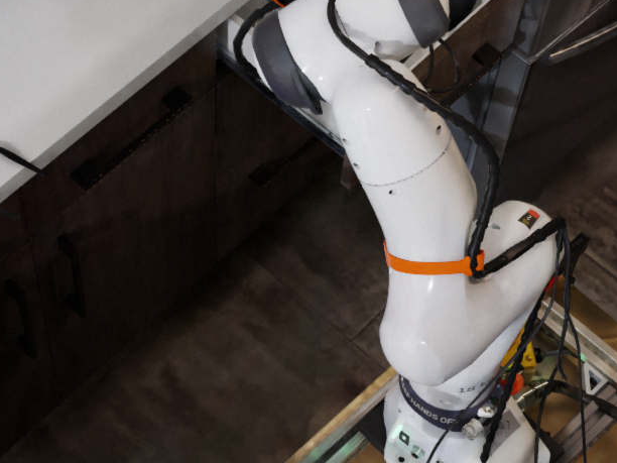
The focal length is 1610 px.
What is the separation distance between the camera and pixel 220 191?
109.56 inches

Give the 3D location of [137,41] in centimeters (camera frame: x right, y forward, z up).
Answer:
(-24.3, 228.6, 27.0)

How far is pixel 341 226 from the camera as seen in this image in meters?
3.157

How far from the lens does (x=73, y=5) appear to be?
2.313 meters

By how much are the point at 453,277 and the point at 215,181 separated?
3.505 ft

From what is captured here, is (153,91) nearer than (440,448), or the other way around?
(440,448)

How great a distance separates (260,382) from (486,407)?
106.2 cm

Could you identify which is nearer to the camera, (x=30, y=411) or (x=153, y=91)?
(x=153, y=91)

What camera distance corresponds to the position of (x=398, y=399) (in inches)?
79.74

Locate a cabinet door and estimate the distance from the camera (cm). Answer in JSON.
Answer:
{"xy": [137, 275], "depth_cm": 273.7}

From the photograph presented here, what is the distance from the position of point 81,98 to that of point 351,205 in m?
1.040

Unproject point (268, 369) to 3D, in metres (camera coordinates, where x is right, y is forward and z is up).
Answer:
(-0.074, 2.993, -0.256)

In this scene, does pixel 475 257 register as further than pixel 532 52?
No

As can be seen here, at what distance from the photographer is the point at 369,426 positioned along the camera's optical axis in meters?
2.089

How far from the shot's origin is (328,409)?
9.709 feet

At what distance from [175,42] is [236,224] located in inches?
27.76

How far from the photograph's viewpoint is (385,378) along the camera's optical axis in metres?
2.191

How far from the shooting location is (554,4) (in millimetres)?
2485
